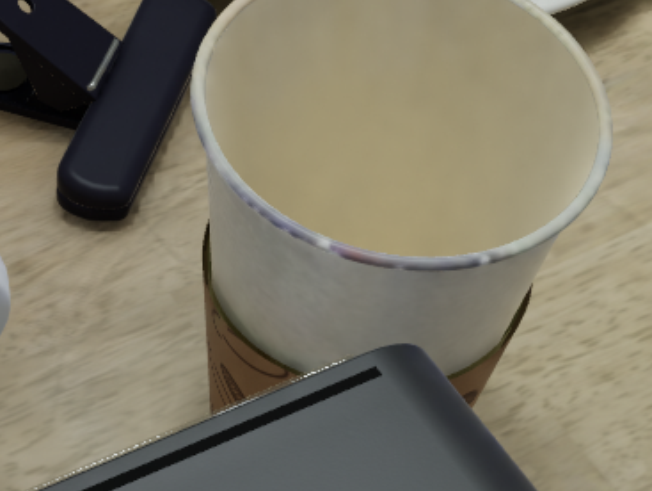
depth reading for the black clip at x=109, y=164 (inches): 21
depth of the point at x=423, y=346 (inches): 16
the point at x=562, y=249 camera distance (inches): 21
range to the paper cup at x=368, y=159 (inches): 19
camera-to-point at x=389, y=193 distance (inches): 19
estimated depth of the point at x=386, y=121 (inches): 19
the point at x=587, y=433 camera distance (inches): 20
